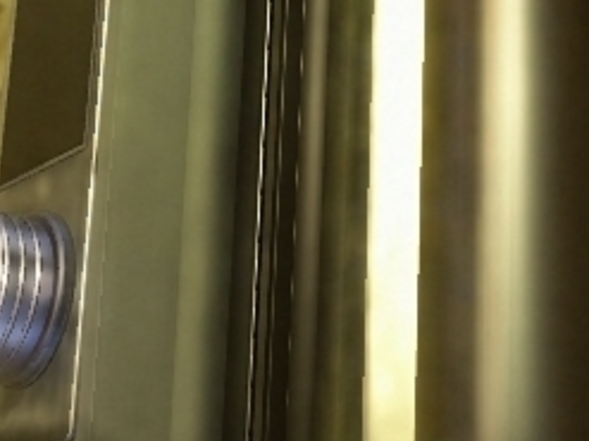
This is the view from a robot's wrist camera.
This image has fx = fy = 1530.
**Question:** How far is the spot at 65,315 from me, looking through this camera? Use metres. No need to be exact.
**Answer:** About 0.28 m

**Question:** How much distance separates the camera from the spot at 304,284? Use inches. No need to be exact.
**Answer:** About 10 in

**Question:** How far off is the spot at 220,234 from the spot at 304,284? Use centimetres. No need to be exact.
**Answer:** About 3 cm

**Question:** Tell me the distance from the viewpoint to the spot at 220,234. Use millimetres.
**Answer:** About 269 mm

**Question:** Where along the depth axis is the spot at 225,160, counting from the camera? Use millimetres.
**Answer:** About 273 mm

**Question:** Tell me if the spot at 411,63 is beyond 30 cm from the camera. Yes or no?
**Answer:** No

